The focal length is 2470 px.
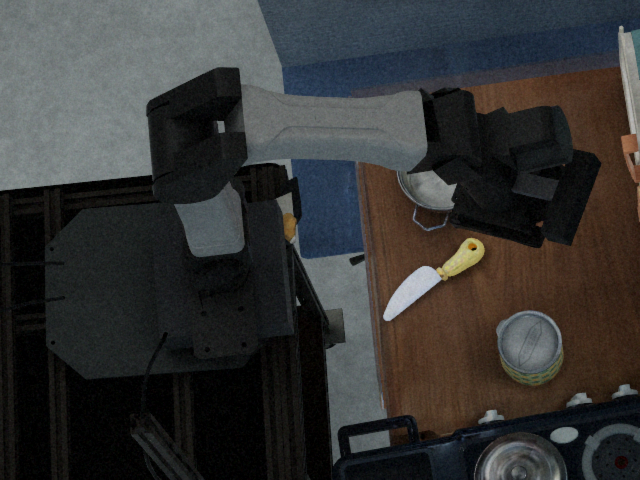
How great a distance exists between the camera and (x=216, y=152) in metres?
2.236

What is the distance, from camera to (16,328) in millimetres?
2772

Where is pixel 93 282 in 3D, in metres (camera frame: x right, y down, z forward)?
(-0.250, 0.047, 2.732)

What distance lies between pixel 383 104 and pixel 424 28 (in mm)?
680

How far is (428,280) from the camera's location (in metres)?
2.644

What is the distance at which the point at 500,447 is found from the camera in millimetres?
2524

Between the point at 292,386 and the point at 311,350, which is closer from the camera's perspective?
the point at 292,386

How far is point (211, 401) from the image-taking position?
2.737 m

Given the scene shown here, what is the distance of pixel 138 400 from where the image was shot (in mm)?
2748

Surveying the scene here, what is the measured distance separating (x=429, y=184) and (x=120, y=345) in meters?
0.381

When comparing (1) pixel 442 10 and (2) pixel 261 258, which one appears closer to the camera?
(2) pixel 261 258

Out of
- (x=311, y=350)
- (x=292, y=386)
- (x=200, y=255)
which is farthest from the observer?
(x=311, y=350)

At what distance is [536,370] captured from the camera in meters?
2.549

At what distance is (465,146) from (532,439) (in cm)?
36.4

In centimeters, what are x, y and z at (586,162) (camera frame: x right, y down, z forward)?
(26.0, -7.6, 241.7)

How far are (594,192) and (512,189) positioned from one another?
242mm

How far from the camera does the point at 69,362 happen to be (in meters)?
2.705
